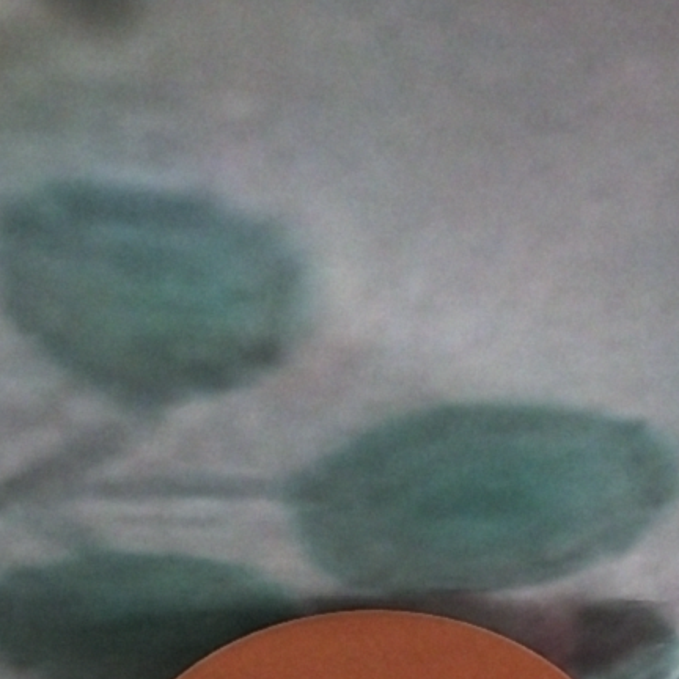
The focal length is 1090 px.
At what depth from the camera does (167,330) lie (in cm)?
8.2

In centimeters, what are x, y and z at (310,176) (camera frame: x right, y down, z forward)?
(-0.2, -1.1, 7.3)

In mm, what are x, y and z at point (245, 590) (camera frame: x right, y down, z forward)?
(-9, 25, 109)

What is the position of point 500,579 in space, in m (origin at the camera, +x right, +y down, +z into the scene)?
(0.017, 0.025, 0.112)

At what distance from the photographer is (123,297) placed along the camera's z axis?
0.261 ft

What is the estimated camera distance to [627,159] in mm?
74

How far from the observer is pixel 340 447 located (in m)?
0.09

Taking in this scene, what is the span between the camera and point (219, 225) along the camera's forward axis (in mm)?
75

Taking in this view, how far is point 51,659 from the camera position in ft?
0.38

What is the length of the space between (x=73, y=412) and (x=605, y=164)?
4.5 cm

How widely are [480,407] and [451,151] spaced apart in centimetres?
2.7

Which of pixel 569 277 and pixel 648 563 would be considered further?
pixel 648 563

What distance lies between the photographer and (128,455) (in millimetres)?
92

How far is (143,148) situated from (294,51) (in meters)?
0.01

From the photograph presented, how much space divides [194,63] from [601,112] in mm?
26

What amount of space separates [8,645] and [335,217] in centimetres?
6.4

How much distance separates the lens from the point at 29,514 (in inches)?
3.83

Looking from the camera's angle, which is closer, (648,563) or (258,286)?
(258,286)

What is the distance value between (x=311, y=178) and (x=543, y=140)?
0.051 feet

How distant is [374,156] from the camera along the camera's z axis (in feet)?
0.24
